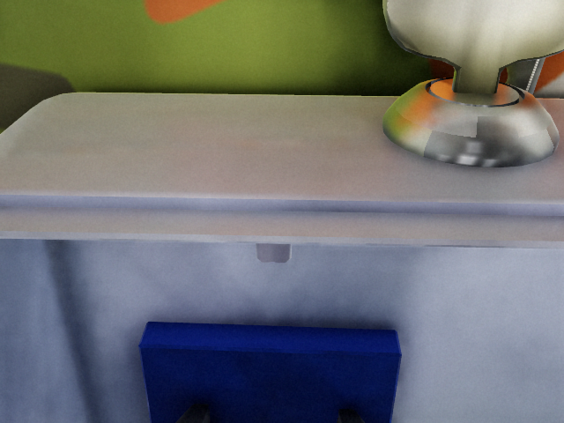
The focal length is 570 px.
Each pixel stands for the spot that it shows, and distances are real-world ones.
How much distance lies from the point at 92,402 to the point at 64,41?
6.9 cm

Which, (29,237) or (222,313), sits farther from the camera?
(222,313)

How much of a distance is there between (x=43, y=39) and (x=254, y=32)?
0.031m

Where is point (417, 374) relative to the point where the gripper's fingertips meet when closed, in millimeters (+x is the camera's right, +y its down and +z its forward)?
(27, -11, 0)

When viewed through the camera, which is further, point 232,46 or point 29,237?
point 232,46

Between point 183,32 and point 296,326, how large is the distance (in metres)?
0.053

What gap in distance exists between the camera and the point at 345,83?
0.278ft

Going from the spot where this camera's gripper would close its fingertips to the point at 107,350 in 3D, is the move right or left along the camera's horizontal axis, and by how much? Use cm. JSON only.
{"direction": "left", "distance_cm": 3.1}

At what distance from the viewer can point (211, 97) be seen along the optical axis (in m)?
0.077

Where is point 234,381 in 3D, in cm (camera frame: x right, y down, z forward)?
(-0.8, 3.0, 10.0)

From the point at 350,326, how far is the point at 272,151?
0.163 feet

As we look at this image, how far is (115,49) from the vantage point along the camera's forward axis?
8.3 cm

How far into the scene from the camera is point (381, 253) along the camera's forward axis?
9.3 cm

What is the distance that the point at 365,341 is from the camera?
0.098 metres

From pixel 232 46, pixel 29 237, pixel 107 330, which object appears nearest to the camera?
pixel 29 237

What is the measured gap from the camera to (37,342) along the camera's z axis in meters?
0.090

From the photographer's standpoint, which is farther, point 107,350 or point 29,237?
point 107,350

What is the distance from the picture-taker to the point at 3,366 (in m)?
0.080

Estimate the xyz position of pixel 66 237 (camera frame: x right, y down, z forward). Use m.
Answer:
(-0.019, 0.002, 0.050)

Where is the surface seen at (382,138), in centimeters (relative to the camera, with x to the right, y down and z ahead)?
(1.1, -0.8, 6.5)

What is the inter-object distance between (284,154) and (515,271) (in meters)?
0.053

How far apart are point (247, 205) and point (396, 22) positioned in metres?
0.026

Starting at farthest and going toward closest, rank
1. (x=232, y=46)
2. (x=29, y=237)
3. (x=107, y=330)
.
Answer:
(x=107, y=330) > (x=232, y=46) > (x=29, y=237)

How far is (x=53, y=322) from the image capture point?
0.315 ft

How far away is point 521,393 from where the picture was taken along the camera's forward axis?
0.108 m

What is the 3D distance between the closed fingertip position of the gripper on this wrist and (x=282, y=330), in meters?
0.021
